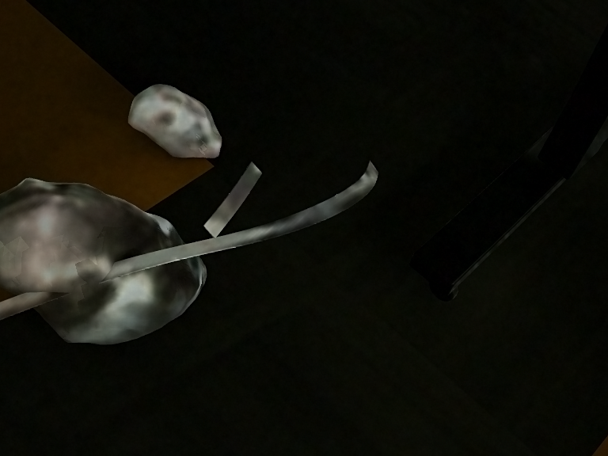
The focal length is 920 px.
How much distance separates the camera from the surface at <270, 191>? Answer in cm. Roughly is fine.
About 125 cm
Is the surface at <316, 432> nearer to the camera than the surface at <508, 147>, or the other way round?
The surface at <316, 432>
What's the depth to the surface at <579, 5>? Answer in cm. Roughly is fine.
About 161 cm
How far does the surface at <510, 100> lie from the point of view of this shot? Answer in cm. Roughly is fine.
About 144 cm
Tell me how far into the scene the surface at <564, 189> sits, measured from the camera. Answer in cm. Roughly is fine.
About 134 cm
